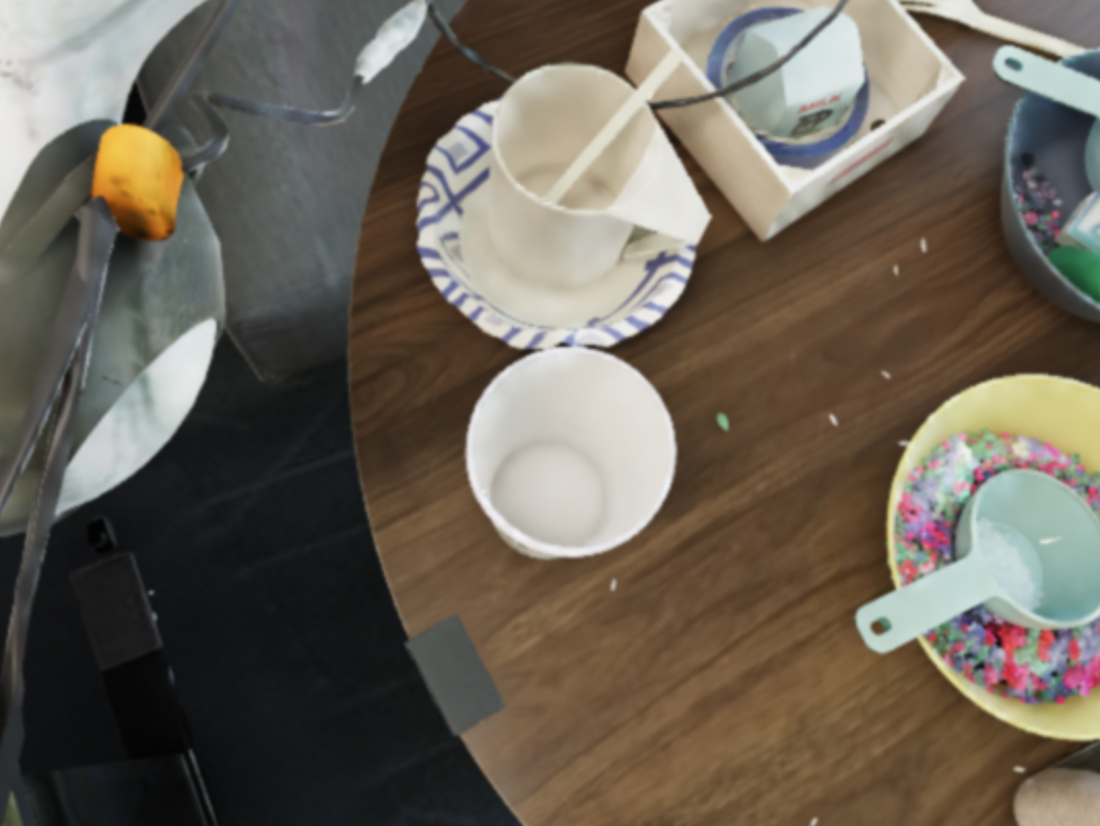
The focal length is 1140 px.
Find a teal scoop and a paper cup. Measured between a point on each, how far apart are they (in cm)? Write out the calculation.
Teal scoop: pixel (1030, 558), depth ≈ 59.6 cm
Paper cup: pixel (611, 471), depth ≈ 56.9 cm
Gap in the image plane ≈ 22.4 cm
Depth gap = 59.6 − 56.9 = 2.7 cm
Total distance = √(gap in the image plane² + depth gap²) = √(22.4² + 2.7²) = 22.6 cm
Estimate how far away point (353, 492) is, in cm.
158.3
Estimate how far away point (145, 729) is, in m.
1.371
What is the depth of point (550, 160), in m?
0.635
